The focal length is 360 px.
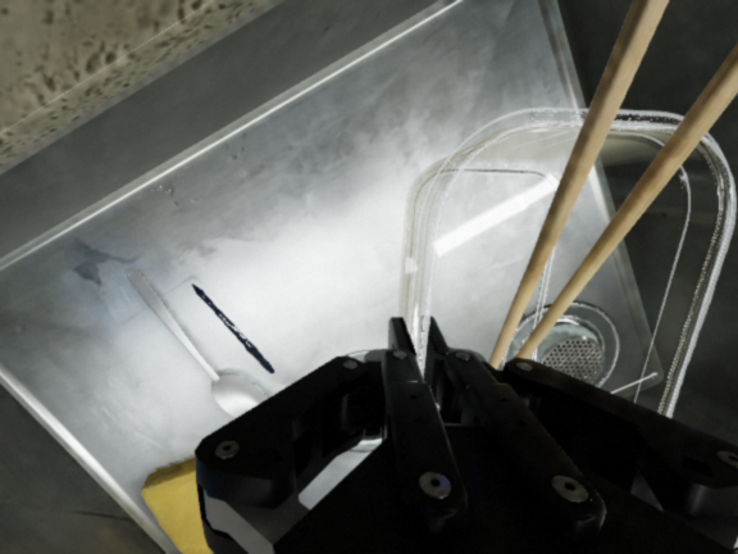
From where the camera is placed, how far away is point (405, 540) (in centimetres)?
6.5

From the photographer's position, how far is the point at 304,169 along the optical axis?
0.918 ft

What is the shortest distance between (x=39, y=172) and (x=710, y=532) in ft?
0.811

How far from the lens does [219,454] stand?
0.078 meters

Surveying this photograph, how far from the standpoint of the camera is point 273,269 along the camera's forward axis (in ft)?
0.992

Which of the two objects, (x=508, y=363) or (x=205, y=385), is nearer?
(x=508, y=363)

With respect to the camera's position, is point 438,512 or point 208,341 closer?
point 438,512

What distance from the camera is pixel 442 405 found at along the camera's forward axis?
129 millimetres

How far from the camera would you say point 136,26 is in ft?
0.363

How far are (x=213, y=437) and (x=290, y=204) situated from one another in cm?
22.7

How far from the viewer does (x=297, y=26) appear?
0.518 ft

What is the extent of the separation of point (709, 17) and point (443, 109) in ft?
0.465

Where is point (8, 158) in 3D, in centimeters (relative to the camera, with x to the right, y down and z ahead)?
(-13.9, -4.6, 12.8)

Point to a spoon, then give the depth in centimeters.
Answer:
(224, 390), 32.8 centimeters

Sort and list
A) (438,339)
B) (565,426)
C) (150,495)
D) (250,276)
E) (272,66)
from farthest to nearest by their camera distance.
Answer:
(150,495), (250,276), (272,66), (438,339), (565,426)

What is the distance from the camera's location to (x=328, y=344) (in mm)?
335

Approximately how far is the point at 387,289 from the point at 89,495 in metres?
0.332

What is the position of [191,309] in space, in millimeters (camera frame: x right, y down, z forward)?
(-155, 28, 302)
